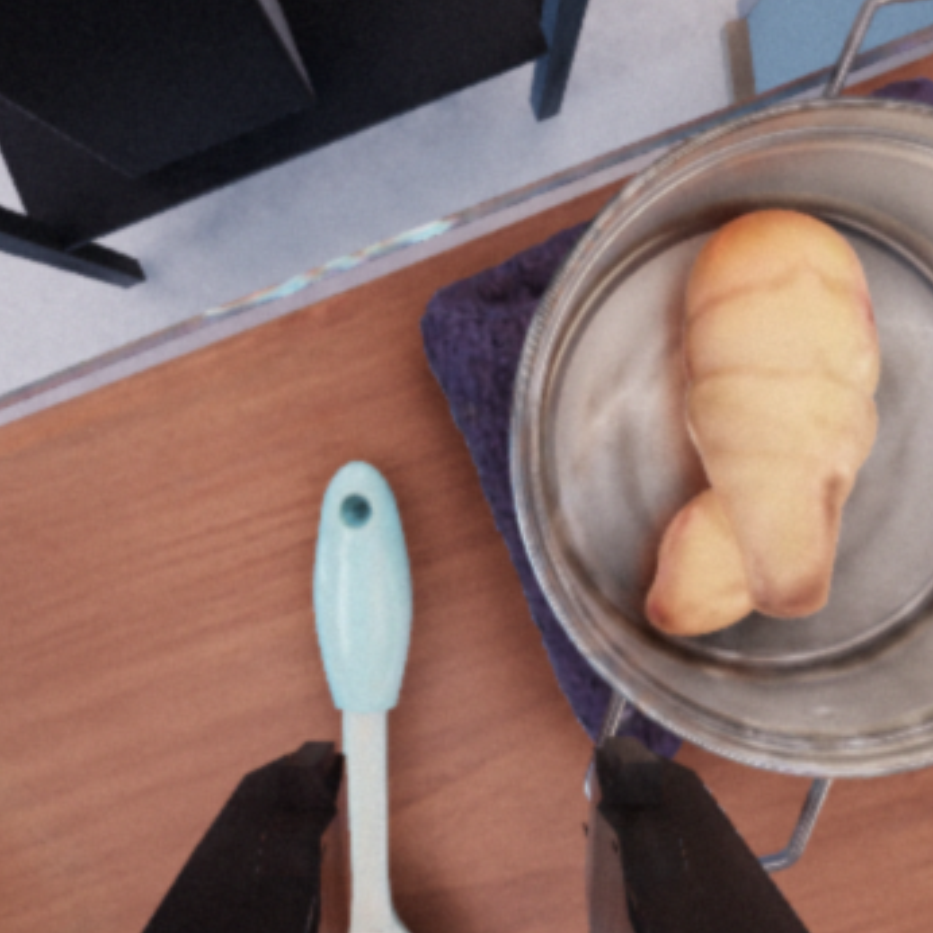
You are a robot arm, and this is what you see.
Please tell me the depth of the light yellow food located at (753, 324) as seen from the camera. Report lengths in inches. Use a full sentence. -> From where the picture was taken, the light yellow food located at (753, 324) is about 5.2 inches away.
How wide is the light yellow food located at (753, 324) where the fingers would close on it? Report lengths in inches. Use a full sentence. -> The true width of the light yellow food located at (753, 324) is 1.2 inches.
So how long's the light yellow food located at (753, 324)? Report lengths in inches. Use a full sentence. -> Physically, the light yellow food located at (753, 324) is about 2.6 inches in length.
